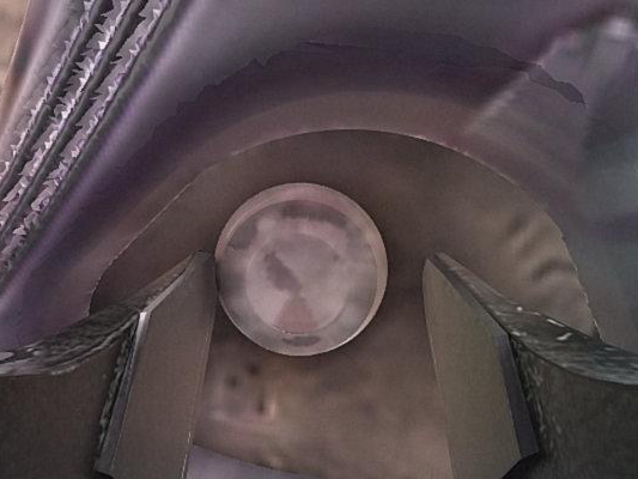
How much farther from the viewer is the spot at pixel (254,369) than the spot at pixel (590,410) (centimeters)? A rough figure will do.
Close to 9cm.

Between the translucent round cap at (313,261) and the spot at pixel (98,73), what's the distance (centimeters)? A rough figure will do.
7cm or so.

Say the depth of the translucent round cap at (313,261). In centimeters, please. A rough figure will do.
It's roughly 13cm from the lens.

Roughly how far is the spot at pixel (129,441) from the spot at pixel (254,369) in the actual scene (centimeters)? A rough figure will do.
I'd say 7cm.

